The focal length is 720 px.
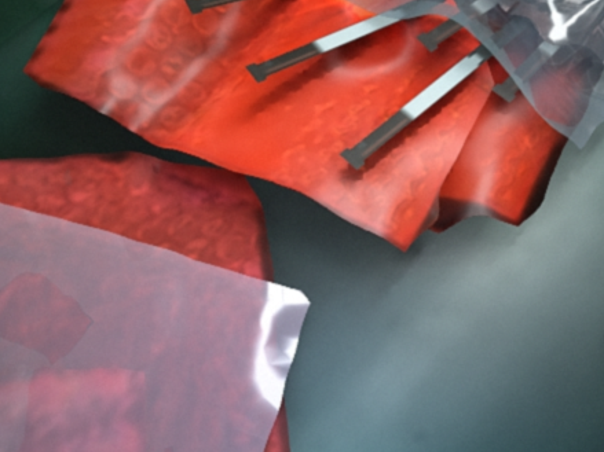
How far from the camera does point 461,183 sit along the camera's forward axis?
24.0cm

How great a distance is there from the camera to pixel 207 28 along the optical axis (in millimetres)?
266

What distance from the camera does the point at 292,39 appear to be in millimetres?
259

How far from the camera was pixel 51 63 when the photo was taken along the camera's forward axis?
0.841 ft

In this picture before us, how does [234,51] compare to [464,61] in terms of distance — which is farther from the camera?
[234,51]

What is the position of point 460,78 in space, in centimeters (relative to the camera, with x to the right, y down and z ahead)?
(5.4, -5.0, 24.1)

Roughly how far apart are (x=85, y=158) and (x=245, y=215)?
0.205 ft

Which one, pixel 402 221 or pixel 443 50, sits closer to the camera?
pixel 402 221

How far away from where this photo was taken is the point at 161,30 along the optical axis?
258 millimetres

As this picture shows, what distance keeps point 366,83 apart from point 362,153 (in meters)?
0.039

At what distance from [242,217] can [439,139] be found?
7.4cm

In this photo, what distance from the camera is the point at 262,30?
0.266m

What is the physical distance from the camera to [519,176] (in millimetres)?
241

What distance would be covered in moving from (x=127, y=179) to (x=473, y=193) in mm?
123

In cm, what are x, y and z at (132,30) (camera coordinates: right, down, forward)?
(-5.9, -6.8, 25.5)

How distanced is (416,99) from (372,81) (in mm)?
23

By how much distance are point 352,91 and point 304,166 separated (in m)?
0.037

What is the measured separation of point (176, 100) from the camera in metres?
0.257

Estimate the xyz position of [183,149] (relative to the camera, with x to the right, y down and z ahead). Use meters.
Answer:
(-0.039, -0.026, 0.242)

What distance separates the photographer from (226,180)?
261 millimetres
